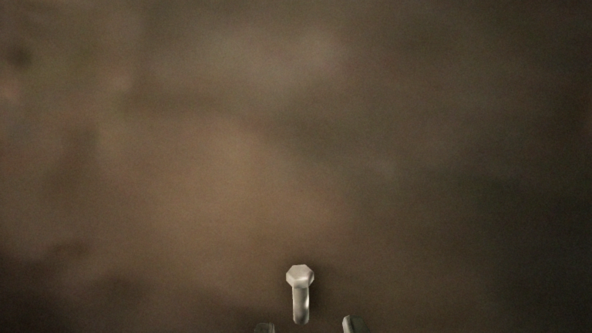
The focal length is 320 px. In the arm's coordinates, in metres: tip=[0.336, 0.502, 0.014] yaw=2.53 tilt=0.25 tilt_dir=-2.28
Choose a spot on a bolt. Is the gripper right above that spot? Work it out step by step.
Bolt: pixel (297, 276)
Going straight down, the gripper lands at: (306, 308)
Gap right in the image ≈ -0.003 m
Gap up in the image ≈ 0.014 m
Image right, in the arm's axes = (cos(yaw), sin(yaw)) = (cos(2.53), sin(2.53)) = (-0.819, 0.574)
Image up, in the arm's axes = (-sin(yaw), cos(yaw)) = (-0.574, -0.819)
Move = gap right × image right + gap up × image up = -0.003 × (-0.819, 0.574) + 0.014 × (-0.574, -0.819) = (-0.006, -0.013) m
Target = tip + move = (0.336, 0.502) + (-0.006, -0.013) = (0.330, 0.489) m
Distance to move = √((-0.006)² + (-0.013)²) = 0.014 m
Lined up (within 0.02 m)? 0.014 < 0.02, so yes
